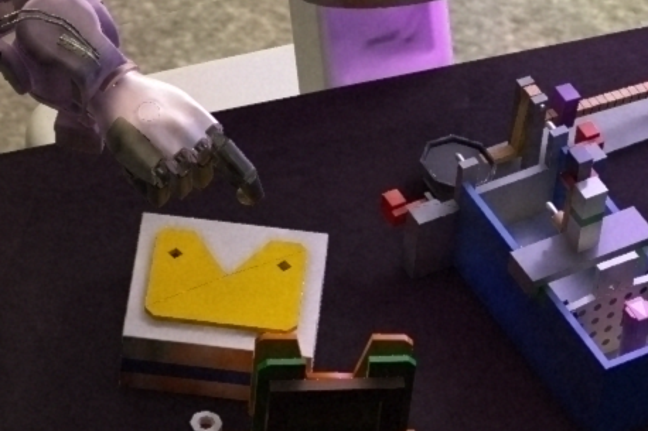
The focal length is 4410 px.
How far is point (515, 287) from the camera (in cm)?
440.8
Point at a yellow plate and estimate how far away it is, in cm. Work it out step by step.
Position in the image: (197, 294)
Opposite edges: (150, 272), (302, 290)
Size in pixels = √((302 − 150)² + (290 − 272)²) = 153 px
True size ≈ 15.0 cm
Distance from the camera = focal length × true size ÷ size in pixels = 4410 × 15.0 ÷ 153 = 432.4 cm
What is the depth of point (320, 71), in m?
4.801
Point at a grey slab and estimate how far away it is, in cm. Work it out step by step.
Position in the image: (548, 262)
Opposite edges: (515, 279), (605, 204)
Size in pixels = √((605 − 515)² + (279 − 204)²) = 117 px
True size ≈ 11.9 cm
Distance from the camera = focal length × true size ÷ size in pixels = 4410 × 11.9 ÷ 117 = 448.5 cm
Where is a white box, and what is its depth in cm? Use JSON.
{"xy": [188, 372], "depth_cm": 432.7}
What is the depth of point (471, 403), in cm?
439.6
